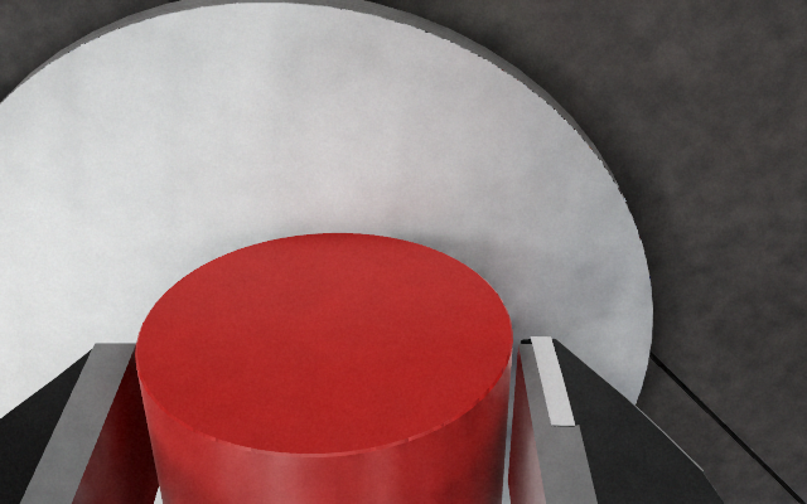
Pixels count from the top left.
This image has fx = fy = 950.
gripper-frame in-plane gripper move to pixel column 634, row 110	47 millimeters to the right; 38 millimeters up
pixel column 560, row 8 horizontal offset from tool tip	34 millimeters to the right
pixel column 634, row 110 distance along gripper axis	24 millimeters
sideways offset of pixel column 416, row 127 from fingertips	13 millimeters to the right
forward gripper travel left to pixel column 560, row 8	24 millimeters
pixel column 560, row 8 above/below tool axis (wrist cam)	54 millimeters up
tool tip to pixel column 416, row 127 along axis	17 millimeters
